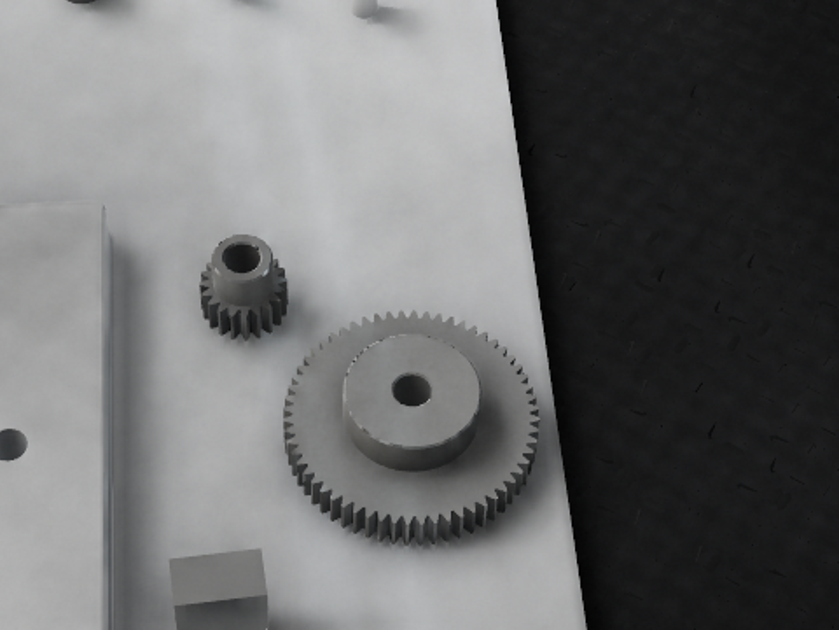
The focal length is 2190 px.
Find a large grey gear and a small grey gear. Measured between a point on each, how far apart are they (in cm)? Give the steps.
Large grey gear: pixel (366, 412), depth ~ 52.5 cm
Small grey gear: pixel (228, 284), depth ~ 55.1 cm
Offset in the image plane ~ 4.5 cm
Depth offset = 55.1 - 52.5 = 2.6 cm
Distance = sqrt(offset in the image plane**2 + depth offset**2) = sqrt(4.5**2 + 2.6**2) = 5.2 cm
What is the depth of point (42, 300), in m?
0.555
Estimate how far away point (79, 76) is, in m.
0.619
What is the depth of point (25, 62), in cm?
62.2
